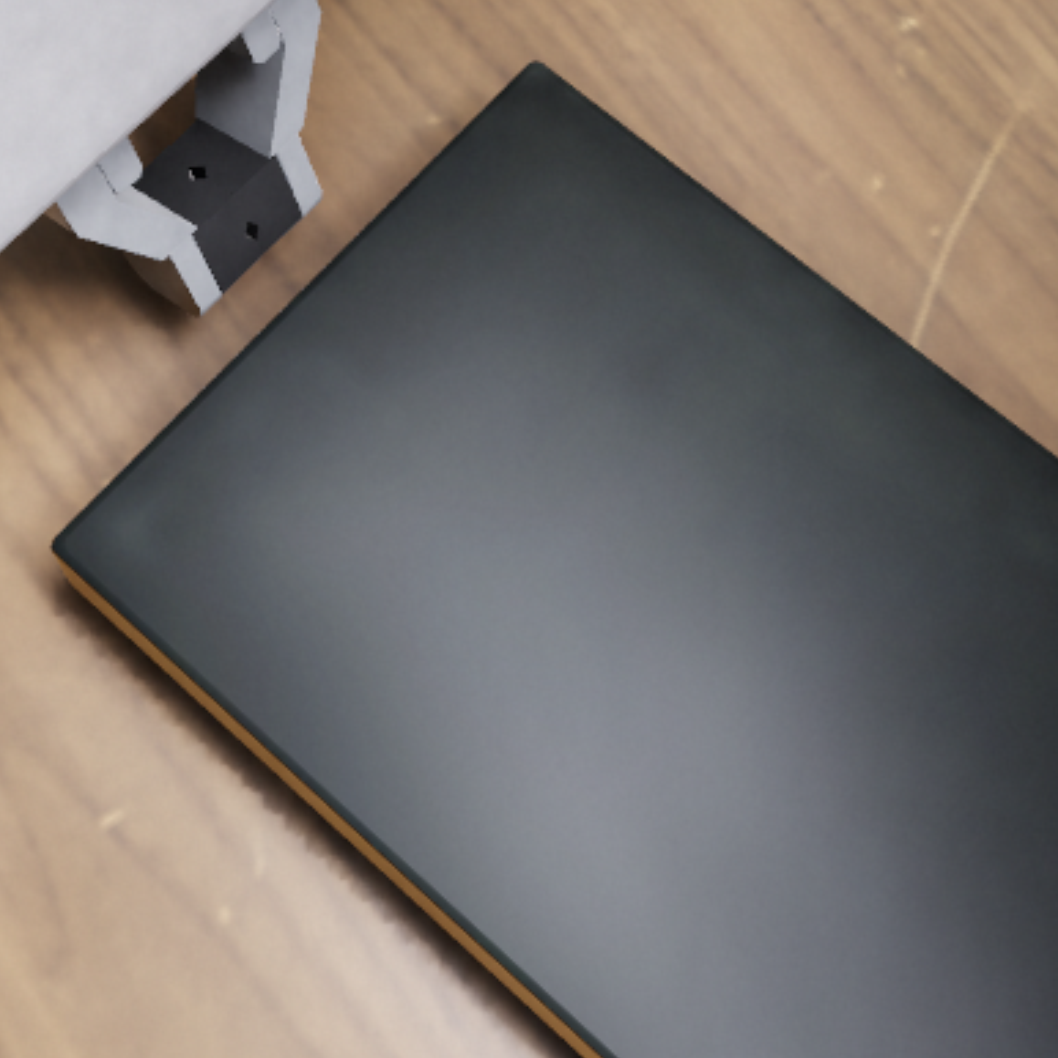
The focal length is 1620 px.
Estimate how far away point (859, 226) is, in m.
0.28
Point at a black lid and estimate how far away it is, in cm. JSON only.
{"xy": [834, 741], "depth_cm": 23.1}
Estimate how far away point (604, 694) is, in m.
0.23
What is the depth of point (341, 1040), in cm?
23.5
